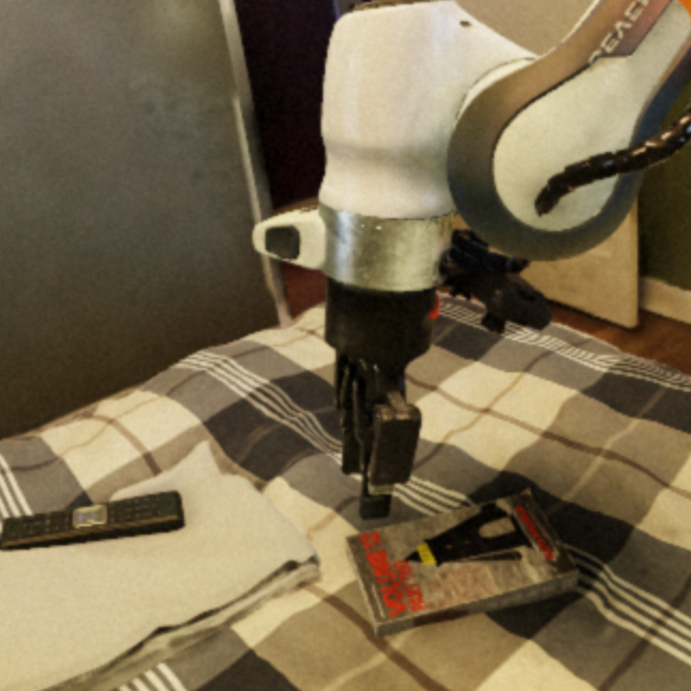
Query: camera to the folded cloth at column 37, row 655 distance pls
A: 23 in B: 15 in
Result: A
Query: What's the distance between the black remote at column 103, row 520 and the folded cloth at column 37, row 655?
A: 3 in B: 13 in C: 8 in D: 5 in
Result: C
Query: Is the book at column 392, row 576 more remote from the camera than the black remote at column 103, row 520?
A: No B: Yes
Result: A
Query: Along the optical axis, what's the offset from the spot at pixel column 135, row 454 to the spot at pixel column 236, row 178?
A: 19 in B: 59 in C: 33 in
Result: B
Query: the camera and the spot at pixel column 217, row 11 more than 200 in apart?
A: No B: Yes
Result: A
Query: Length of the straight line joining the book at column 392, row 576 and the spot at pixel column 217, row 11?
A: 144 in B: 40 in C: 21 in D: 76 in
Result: D
